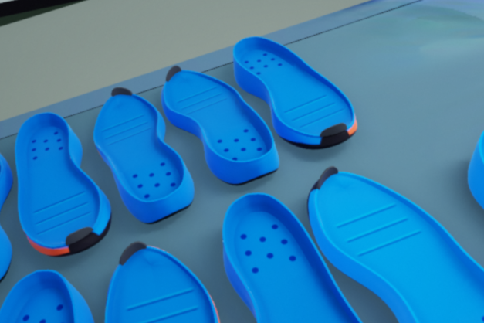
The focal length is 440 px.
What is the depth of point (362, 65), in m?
0.589
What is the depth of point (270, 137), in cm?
46.0
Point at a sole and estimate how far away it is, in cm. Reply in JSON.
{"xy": [140, 129], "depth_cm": 55.2}
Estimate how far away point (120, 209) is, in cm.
47.7
